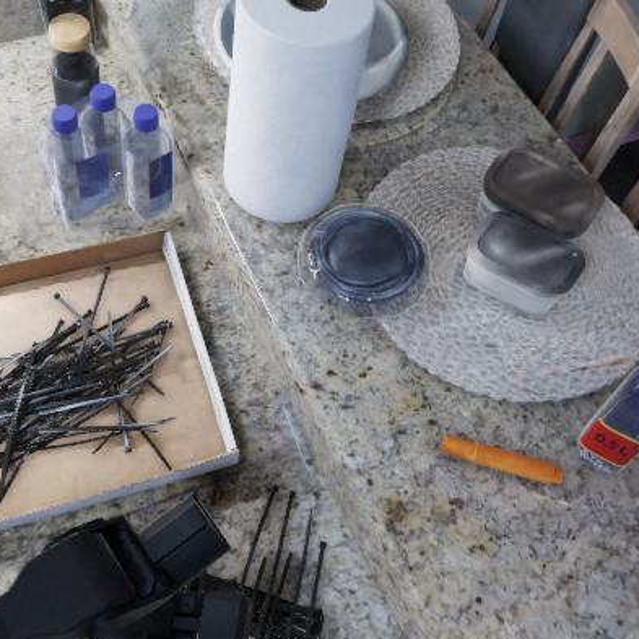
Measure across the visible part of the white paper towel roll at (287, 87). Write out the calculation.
Actual size ≈ 13.9 cm
Opposite edges: (230, 83), (357, 92)
Size in pixels = √((357 − 230)² + (92 − 83)²) = 127 px
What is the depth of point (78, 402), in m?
1.09
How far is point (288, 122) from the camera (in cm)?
98.4
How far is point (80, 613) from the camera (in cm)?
64.8
